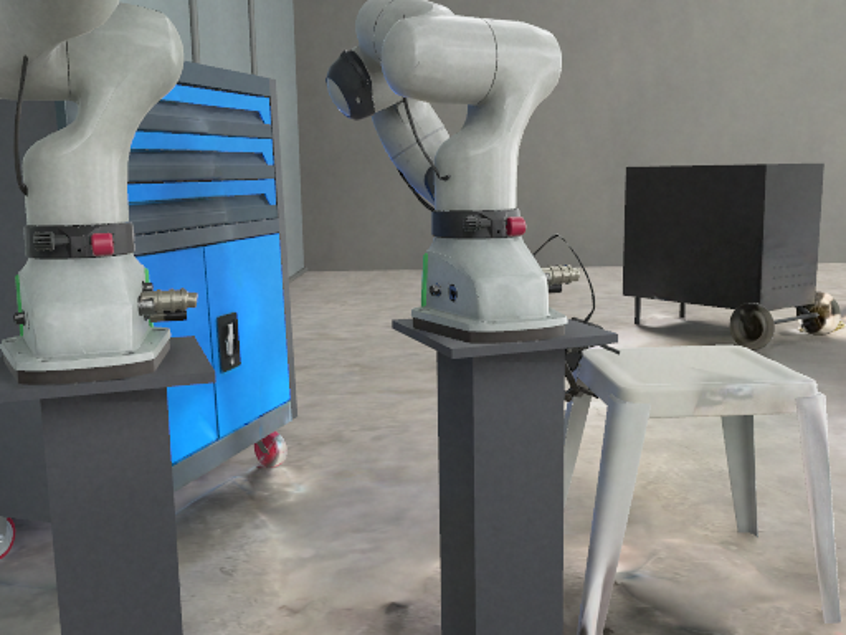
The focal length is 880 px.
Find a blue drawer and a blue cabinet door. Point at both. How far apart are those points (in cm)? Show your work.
Blue drawer: at (240, 159), depth ≈ 206.1 cm
Blue cabinet door: at (242, 305), depth ≈ 205.6 cm
Gap across the image ≈ 34.2 cm
Depth gap = 206.1 − 205.6 = 0.5 cm
Straight-line distance = √(gap across the image² + depth gap²) = √(34.2² + 0.5²) = 34.2 cm
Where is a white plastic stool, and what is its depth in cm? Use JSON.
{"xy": [670, 382], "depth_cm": 145.6}
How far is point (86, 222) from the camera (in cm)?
96.8
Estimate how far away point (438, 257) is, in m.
1.149
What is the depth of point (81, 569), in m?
0.973
